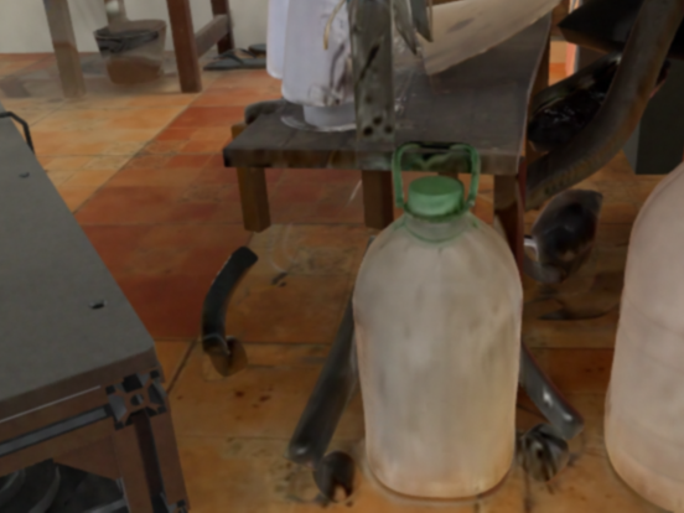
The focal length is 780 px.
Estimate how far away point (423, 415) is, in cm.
74.7
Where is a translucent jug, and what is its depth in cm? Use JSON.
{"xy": [465, 433], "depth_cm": 75.4}
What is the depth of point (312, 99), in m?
0.790
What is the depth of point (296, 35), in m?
0.777
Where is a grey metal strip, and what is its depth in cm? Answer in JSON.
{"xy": [377, 17], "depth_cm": 70.7}
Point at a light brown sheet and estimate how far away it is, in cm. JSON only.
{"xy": [481, 31], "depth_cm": 99.9}
